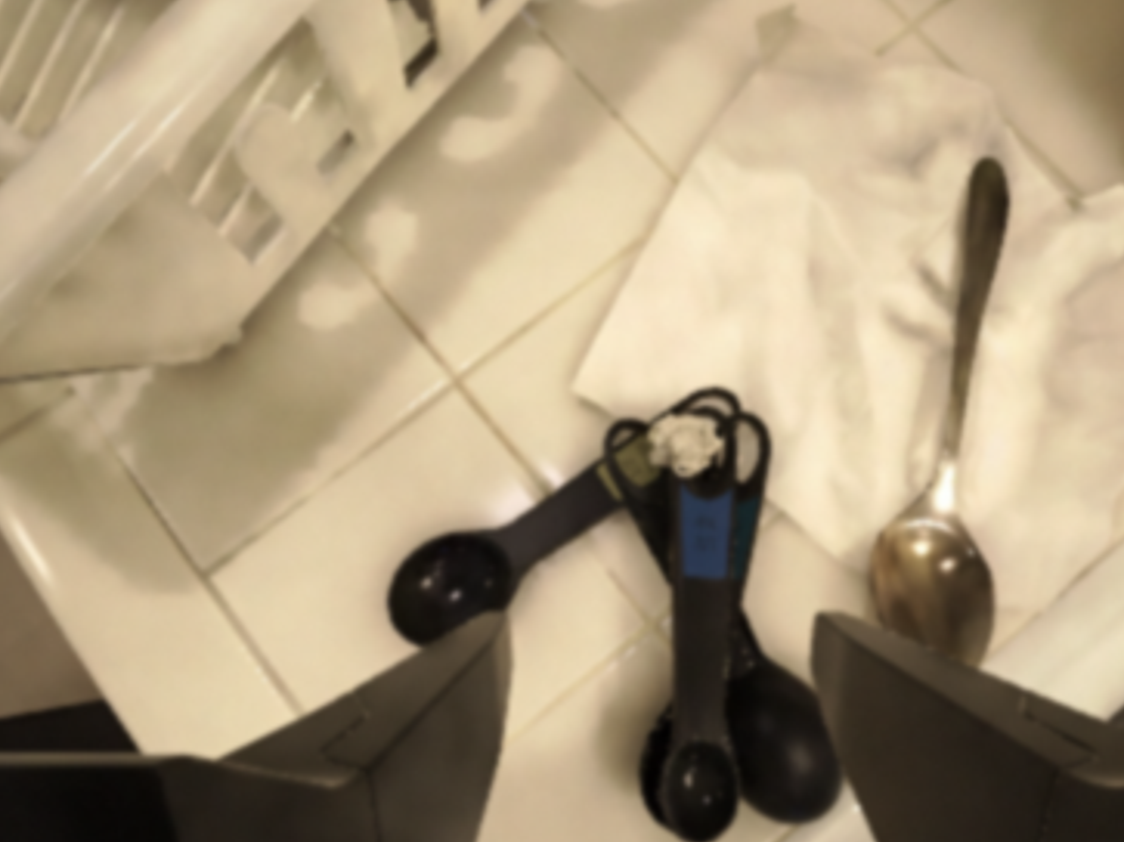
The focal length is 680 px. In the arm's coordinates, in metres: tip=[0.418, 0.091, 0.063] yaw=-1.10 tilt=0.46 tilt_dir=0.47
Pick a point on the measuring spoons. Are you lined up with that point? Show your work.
Measuring spoons: pixel (729, 744)
Going straight down, the gripper lands at: (634, 627)
Offset right in the image ≈ 0.028 m
Offset up in the image ≈ -0.035 m
Image right, in the arm's axes = (cos(yaw), sin(yaw)) = (cos(-1.10), sin(-1.10)) = (0.454, -0.891)
Image up, in the arm's axes = (-sin(yaw), cos(yaw)) = (0.891, 0.454)
Move = offset right · image right + offset up · image up = 0.028 · (0.454, -0.891) + (-0.035) · (0.891, 0.454) = (-0.018, -0.041) m
New position = tip + move = (0.418, 0.091) + (-0.018, -0.041) = (0.400, 0.050) m
Distance to move = √((-0.018)² + (-0.041)²) = 0.045 m
Lined up (within 0.02 m)? 0.045 ≥ 0.02, so no
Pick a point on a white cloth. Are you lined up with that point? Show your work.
White cloth: pixel (815, 199)
Going straight down, the gripper lands at: (634, 627)
Offset right in the image ≈ 0.068 m
Offset up in the image ≈ 0.152 m
Image right, in the arm's axes = (cos(yaw), sin(yaw)) = (cos(-1.10), sin(-1.10)) = (0.454, -0.891)
Image up, in the arm's axes = (-sin(yaw), cos(yaw)) = (0.891, 0.454)
Move = offset right · image right + offset up · image up = 0.068 · (0.454, -0.891) + 0.152 · (0.891, 0.454) = (0.166, 0.008) m
New position = tip + move = (0.418, 0.091) + (0.166, 0.008) = (0.584, 0.099) m
Distance to move = √(0.166² + 0.008²) = 0.166 m
Lined up (within 0.02 m)? 0.166 ≥ 0.02, so no
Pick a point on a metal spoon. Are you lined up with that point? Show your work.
Metal spoon: pixel (936, 558)
Going straight down, the gripper lands at: (634, 627)
Offset right in the image ≈ 0.102 m
Offset up in the image ≈ 0.022 m
Image right, in the arm's axes = (cos(yaw), sin(yaw)) = (cos(-1.10), sin(-1.10)) = (0.454, -0.891)
Image up, in the arm's axes = (-sin(yaw), cos(yaw)) = (0.891, 0.454)
Move = offset right · image right + offset up · image up = 0.102 · (0.454, -0.891) + 0.022 · (0.891, 0.454) = (0.066, -0.081) m
New position = tip + move = (0.418, 0.091) + (0.066, -0.081) = (0.484, 0.010) m
Distance to move = √(0.066² + (-0.081)²) = 0.104 m
Lined up (within 0.02 m)? 0.104 ≥ 0.02, so no
